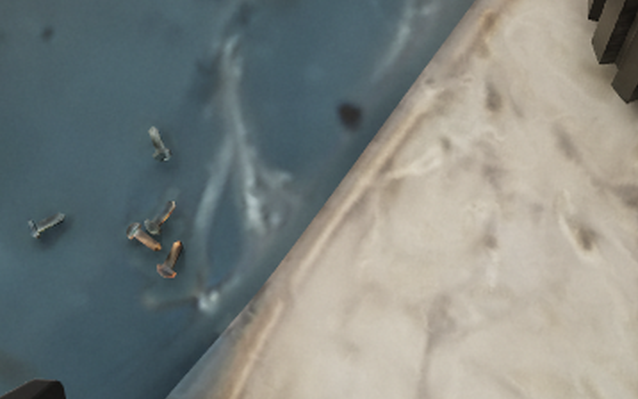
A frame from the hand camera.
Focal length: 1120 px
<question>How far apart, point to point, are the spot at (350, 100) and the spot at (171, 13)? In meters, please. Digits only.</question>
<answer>0.044</answer>
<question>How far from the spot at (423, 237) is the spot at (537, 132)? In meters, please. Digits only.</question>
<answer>0.033</answer>
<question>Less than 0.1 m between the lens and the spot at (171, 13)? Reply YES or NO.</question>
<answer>NO</answer>
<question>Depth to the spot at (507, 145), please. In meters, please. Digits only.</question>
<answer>0.232</answer>
